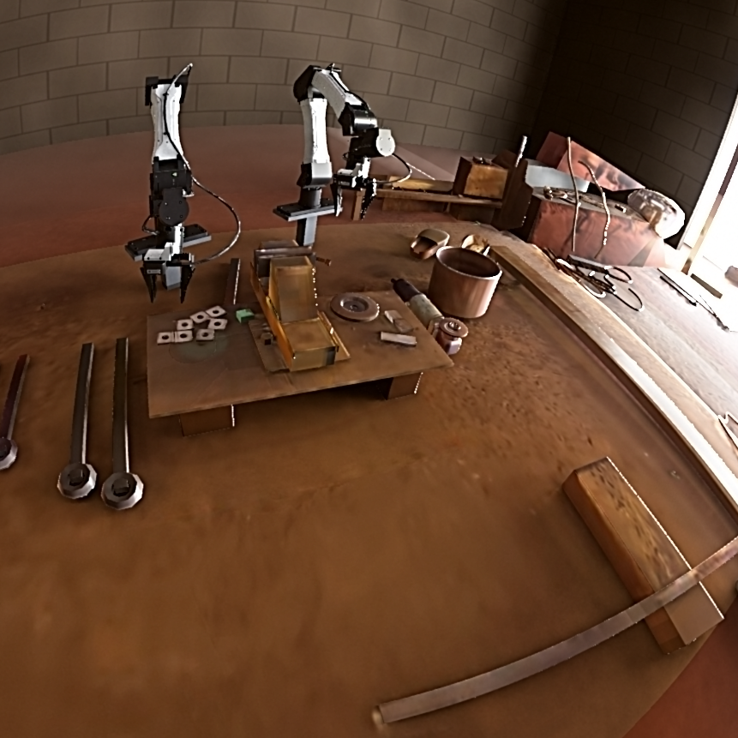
the depth at the spanner at [75, 476]?
A. 1.141 m B. 0.566 m C. 2.300 m
Answer: B
the depth at the yellow clamp at [297, 318]?
A. 0.252 m B. 0.721 m C. 0.358 m D. 0.508 m
Answer: B
the depth at the surface at [531, 281]?
A. 0.640 m B. 1.301 m C. 2.643 m
Answer: B
the depth at the flat rectangular board at [231, 367]?
A. 0.952 m B. 0.679 m C. 0.484 m D. 0.345 m
Answer: B
the depth at the long rail at [655, 405]?
A. 0.546 m B. 0.186 m C. 0.319 m D. 0.934 m
Answer: D
the depth at the wooden block at [647, 572]?
A. 0.265 m B. 0.560 m
Answer: B
